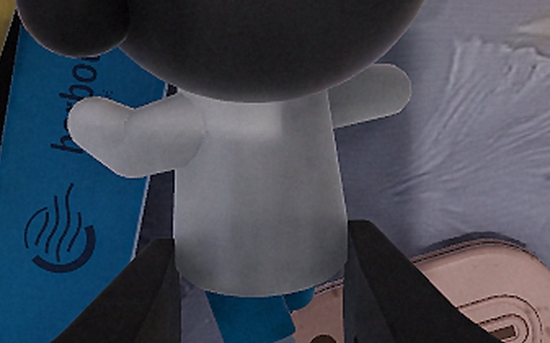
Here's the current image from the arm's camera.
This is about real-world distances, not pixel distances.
The distance of the spot at <549, 146> from the spot at <431, 172> is about two centimetres.
The distance of the spot at <503, 195> from the spot at <111, 46> is about eleven centimetres.
The distance of the spot at <345, 307> from the spot at <529, 216> is about seven centimetres.
